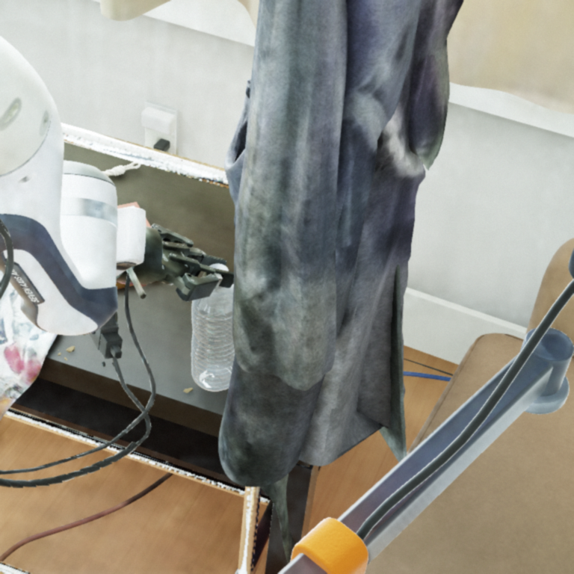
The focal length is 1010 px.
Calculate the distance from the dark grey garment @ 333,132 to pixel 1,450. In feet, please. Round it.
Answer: 4 feet
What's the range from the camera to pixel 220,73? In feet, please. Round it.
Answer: 7 feet
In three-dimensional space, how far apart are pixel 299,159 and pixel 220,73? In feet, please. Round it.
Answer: 4 feet
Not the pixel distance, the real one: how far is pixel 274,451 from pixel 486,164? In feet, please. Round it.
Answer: 3 feet
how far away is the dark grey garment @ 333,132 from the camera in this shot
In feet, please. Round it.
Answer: 3 feet
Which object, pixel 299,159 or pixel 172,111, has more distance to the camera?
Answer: Pixel 172,111
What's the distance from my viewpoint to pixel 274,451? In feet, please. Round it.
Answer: 4 feet
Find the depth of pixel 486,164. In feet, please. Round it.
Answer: 6 feet
